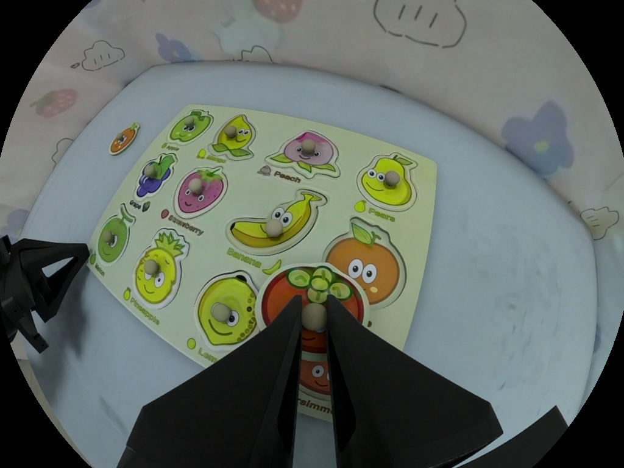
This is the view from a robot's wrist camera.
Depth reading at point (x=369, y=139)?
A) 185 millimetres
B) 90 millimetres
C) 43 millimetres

A

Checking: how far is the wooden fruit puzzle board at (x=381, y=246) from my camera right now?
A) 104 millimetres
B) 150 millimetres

B

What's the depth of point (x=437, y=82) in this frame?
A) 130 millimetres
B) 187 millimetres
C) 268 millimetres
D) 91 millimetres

B

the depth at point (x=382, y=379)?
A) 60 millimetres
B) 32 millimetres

B

